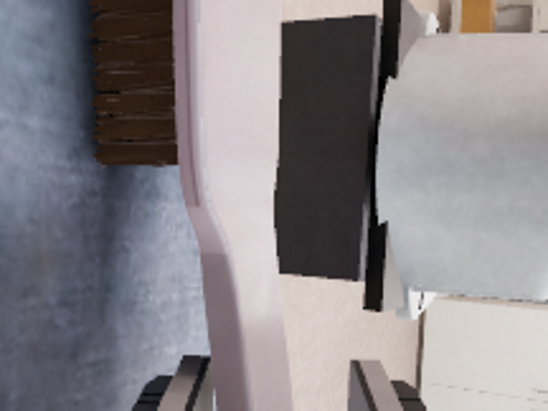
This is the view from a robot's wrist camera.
The camera is separated from point (447, 196) by 32.6 cm.
Point (128, 189) lies at roughly 16.2 cm from the camera.
From point (128, 189) to point (389, 204) it is 19.7 cm.
